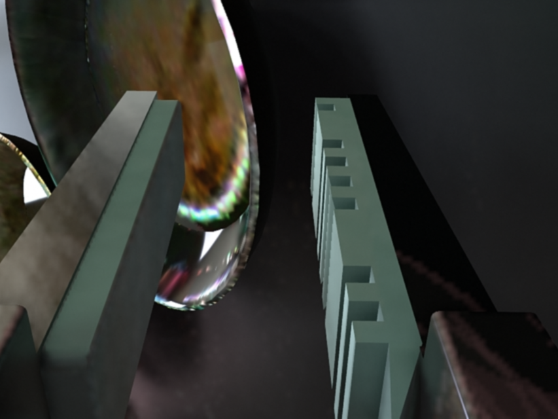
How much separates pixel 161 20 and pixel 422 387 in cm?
10.0

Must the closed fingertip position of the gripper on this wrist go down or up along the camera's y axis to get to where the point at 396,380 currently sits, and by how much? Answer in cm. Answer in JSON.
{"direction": "down", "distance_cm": 1.8}

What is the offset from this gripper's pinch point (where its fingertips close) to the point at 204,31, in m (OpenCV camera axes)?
(-0.010, -0.023, 0.034)

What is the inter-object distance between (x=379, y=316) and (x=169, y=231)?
32 millimetres

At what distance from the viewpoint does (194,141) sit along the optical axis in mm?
127

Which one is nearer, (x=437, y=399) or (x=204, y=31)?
(x=437, y=399)

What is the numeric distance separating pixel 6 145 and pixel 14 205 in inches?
1.27

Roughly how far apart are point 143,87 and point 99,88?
2.0cm

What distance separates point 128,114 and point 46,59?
3.57 inches

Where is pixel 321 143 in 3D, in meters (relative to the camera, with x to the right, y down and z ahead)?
(0.004, -0.007, 0.066)

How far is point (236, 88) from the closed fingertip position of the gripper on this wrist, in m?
0.035

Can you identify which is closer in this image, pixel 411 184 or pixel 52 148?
pixel 411 184

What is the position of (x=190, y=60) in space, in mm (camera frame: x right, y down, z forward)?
(-16, -27, 118)

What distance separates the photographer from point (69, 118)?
0.153m

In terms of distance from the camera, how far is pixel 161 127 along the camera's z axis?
0.222ft

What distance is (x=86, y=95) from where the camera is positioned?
15.1cm

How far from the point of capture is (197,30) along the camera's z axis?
0.374 feet

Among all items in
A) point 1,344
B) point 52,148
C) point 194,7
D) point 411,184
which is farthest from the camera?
point 52,148

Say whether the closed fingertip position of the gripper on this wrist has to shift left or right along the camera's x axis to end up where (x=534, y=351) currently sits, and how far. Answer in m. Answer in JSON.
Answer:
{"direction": "right", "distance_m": 0.016}

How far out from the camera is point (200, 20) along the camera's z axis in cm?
11.2

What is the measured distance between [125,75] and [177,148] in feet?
0.235

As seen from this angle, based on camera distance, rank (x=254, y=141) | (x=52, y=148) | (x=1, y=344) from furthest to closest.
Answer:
(x=52, y=148) > (x=254, y=141) > (x=1, y=344)

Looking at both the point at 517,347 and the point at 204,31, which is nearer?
the point at 517,347

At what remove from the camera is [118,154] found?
2.40 inches

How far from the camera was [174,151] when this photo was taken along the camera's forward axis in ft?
0.231

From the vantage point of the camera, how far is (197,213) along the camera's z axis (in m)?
0.135

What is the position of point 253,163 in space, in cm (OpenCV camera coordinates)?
(-0.4, -0.7, 9.4)
